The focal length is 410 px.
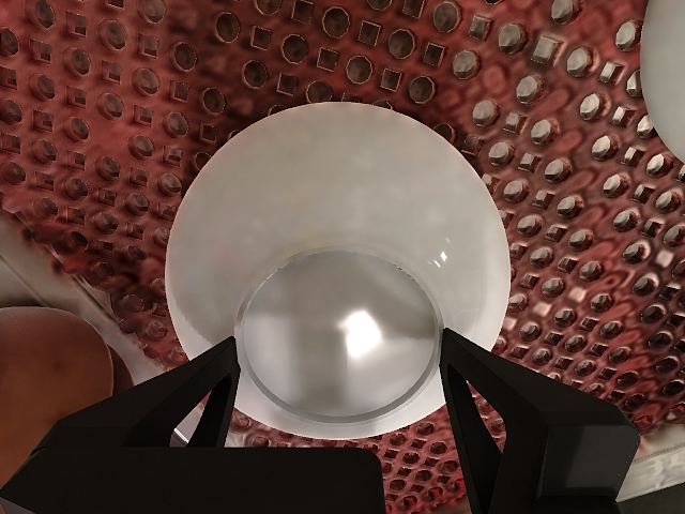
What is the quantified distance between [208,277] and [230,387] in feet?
0.14

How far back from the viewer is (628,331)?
10.42 inches

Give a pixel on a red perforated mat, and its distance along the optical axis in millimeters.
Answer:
(217,60), 201 millimeters

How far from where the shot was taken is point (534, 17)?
191 mm

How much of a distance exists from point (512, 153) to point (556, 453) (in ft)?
0.56

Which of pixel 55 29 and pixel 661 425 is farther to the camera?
pixel 661 425

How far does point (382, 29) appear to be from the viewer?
194mm

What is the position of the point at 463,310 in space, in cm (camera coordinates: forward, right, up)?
(16.4, 4.8, -2.1)

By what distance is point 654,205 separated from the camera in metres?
0.23

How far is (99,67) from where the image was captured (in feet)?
0.67

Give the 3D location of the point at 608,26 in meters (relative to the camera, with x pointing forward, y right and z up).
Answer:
(0.192, 0.123, 0.107)

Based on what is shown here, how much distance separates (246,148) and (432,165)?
2.92 inches

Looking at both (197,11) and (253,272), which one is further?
(197,11)

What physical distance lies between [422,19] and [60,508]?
0.701 feet

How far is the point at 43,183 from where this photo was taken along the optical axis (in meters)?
0.23

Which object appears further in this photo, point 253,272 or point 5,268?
point 5,268

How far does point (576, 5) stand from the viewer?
0.631ft

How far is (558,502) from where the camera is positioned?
0.298 feet
